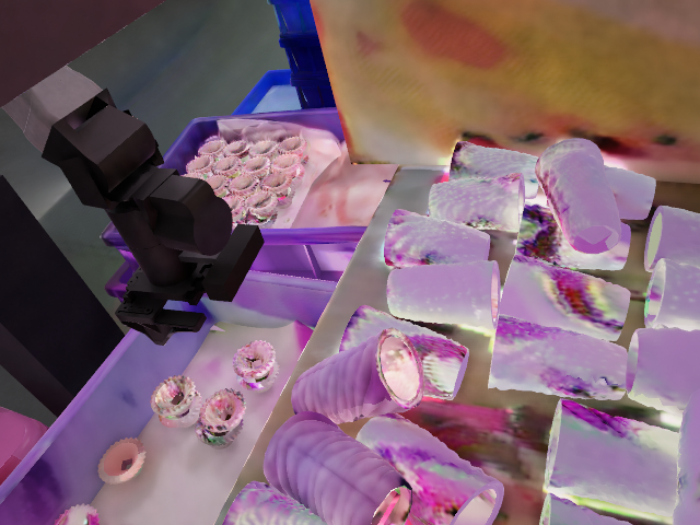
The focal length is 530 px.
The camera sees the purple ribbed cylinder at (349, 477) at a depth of 11.2 in.
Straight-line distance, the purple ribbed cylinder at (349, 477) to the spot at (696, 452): 6.4 in.
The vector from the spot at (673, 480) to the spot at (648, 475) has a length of 0.5 in.
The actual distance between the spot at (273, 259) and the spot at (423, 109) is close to 17.2 in.
